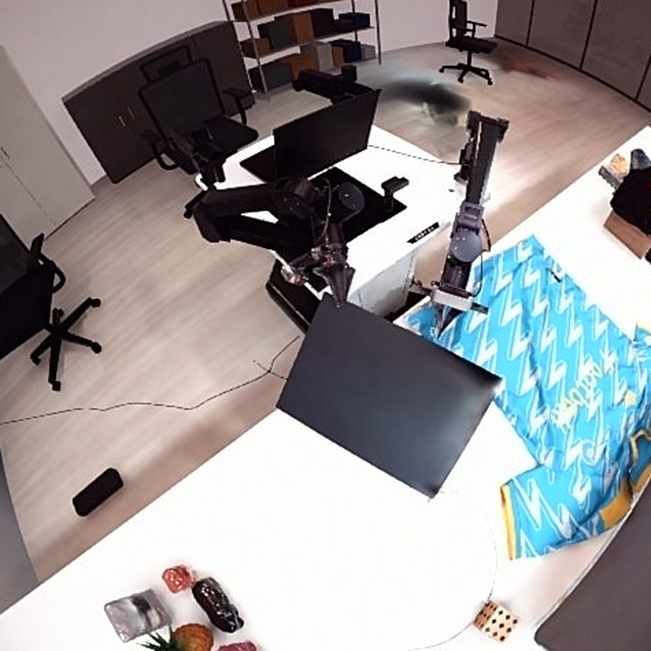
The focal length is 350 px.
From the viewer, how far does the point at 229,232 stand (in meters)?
0.785

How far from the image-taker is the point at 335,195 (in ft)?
1.968

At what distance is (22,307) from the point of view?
1.404m

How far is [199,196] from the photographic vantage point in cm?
220.8

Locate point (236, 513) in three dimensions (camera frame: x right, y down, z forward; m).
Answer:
(-0.177, 0.366, 0.614)

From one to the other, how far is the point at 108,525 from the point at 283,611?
129.3cm

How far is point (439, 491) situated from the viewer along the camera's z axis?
0.590 m

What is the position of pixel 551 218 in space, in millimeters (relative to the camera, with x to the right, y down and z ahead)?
(709, -358, 937)

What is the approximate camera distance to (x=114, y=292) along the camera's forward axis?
201.9 centimetres

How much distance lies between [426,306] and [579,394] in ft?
1.361

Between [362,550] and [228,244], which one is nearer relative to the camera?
[362,550]

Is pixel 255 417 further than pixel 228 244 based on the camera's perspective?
No

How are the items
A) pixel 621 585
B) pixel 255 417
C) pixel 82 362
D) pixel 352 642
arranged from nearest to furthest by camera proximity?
pixel 621 585 < pixel 352 642 < pixel 255 417 < pixel 82 362

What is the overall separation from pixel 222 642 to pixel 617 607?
2.360ft

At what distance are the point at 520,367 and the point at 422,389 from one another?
287 mm

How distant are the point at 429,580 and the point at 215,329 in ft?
5.004

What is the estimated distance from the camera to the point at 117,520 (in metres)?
1.286

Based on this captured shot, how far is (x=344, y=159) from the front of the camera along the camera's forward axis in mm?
1139

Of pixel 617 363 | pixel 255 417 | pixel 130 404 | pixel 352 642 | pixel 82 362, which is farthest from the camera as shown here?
pixel 82 362

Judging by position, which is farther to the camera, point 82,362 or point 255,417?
point 82,362

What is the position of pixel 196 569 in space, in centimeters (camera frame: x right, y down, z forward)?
(-26.1, 48.0, 55.5)

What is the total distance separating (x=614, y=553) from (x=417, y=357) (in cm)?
57.3

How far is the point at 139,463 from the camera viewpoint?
1425mm
